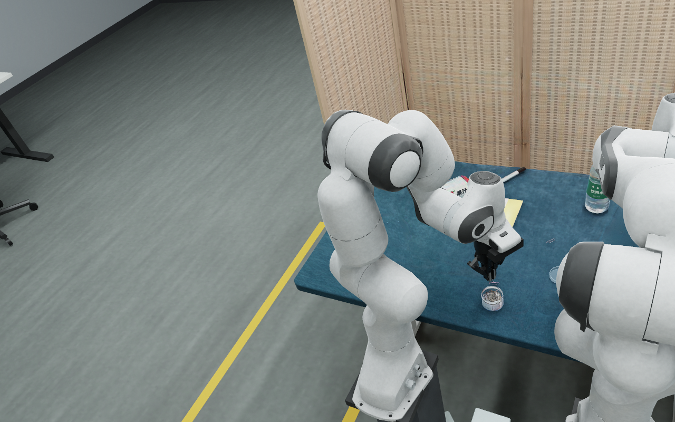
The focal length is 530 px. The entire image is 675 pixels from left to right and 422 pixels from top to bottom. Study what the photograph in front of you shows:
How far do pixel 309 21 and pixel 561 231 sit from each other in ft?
3.453

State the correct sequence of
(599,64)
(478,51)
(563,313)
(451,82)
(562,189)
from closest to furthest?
(563,313) → (562,189) → (599,64) → (478,51) → (451,82)

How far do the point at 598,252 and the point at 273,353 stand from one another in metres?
1.974

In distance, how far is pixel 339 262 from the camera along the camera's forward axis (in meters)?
1.107

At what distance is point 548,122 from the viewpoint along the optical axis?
2.123 metres

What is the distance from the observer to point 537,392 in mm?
2034

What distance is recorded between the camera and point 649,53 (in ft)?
5.838

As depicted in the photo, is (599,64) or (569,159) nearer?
(599,64)

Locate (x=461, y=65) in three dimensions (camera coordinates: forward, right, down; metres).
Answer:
(2.130, 0.493, -0.582)

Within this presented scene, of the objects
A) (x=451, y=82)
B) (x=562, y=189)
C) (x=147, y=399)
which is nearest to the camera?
(x=562, y=189)

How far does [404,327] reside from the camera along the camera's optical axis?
3.999 feet

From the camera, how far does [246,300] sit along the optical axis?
2727 mm

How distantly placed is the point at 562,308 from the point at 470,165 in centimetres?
69.6

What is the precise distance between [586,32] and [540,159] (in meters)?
0.575

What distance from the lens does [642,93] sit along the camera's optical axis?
1.875 m

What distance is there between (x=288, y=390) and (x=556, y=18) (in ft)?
5.837

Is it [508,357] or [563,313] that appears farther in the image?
[508,357]

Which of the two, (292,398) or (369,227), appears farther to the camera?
(292,398)

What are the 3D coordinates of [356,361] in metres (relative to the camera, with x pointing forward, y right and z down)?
(2.310, 0.083, 0.651)

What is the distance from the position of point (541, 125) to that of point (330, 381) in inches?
53.87

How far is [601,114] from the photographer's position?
199.7 cm

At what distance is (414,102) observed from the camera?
234.3 cm

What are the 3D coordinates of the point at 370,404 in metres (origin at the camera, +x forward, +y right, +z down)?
(1.304, 0.080, 0.472)
